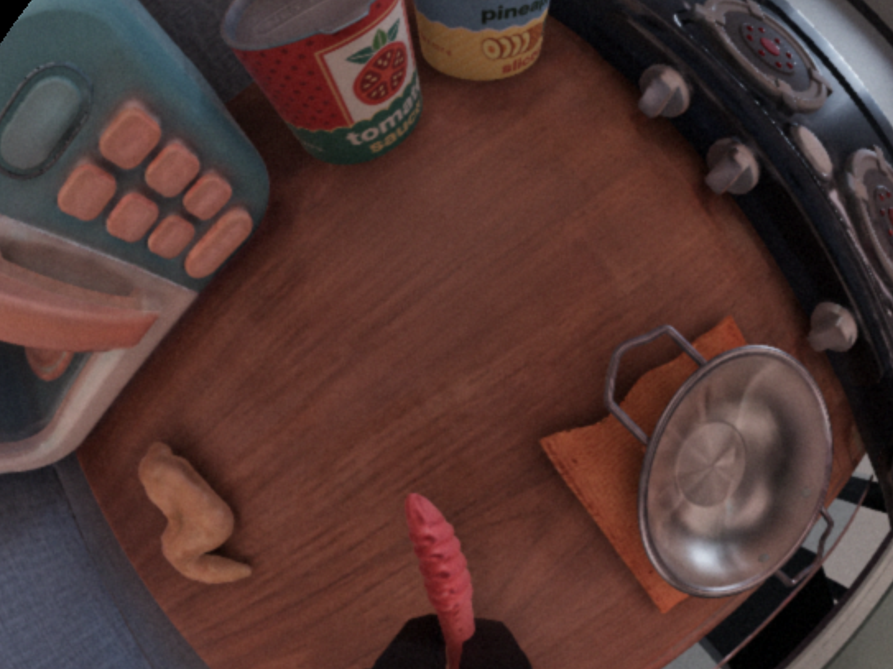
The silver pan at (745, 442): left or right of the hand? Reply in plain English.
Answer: I'd say right.
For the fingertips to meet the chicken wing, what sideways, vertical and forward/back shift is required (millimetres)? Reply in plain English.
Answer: 123 millimetres to the left, 33 millimetres up and 20 millimetres forward.
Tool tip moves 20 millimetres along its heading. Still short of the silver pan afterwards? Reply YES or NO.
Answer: YES
